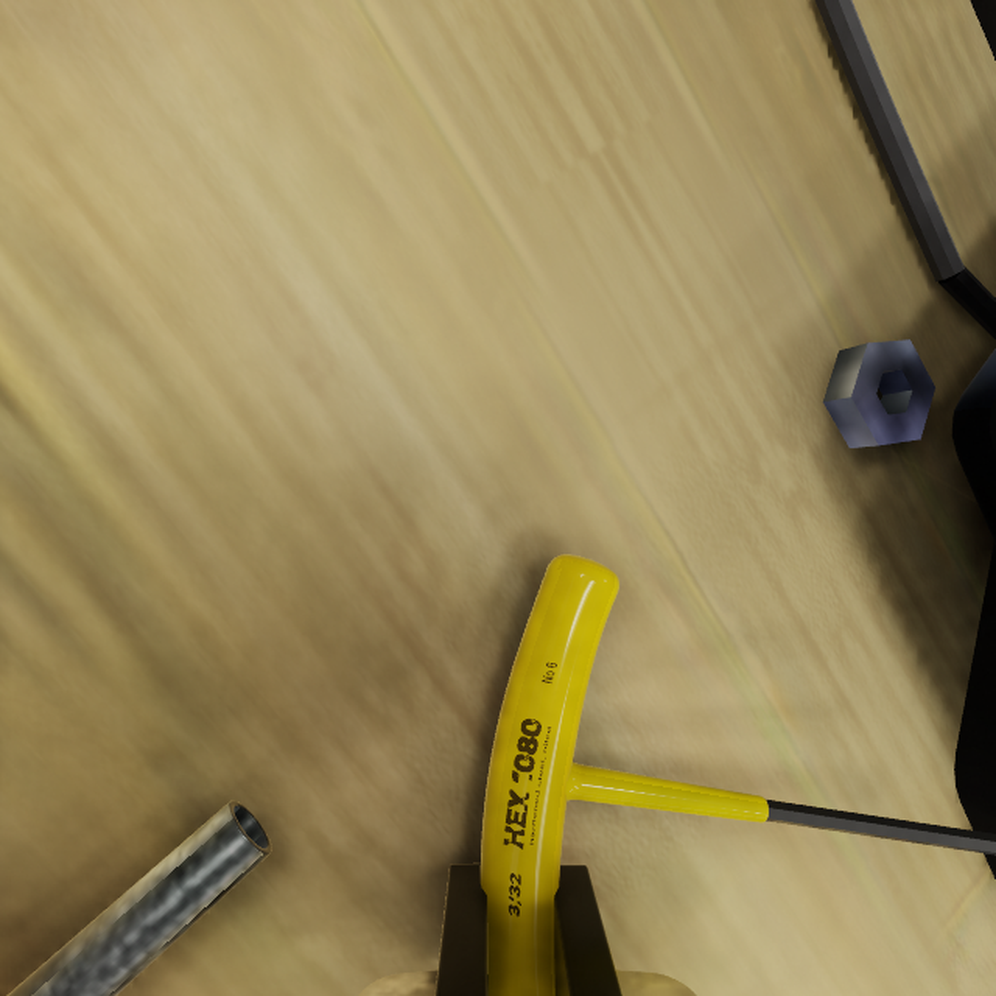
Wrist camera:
Operator: The hex nut @ (906, 417) is on the left or the right of the end effector?
Robot: Right
Operator: Self-check: in my camera frame, up or down to aim at the hex nut @ (906, 417)?
Robot: Up
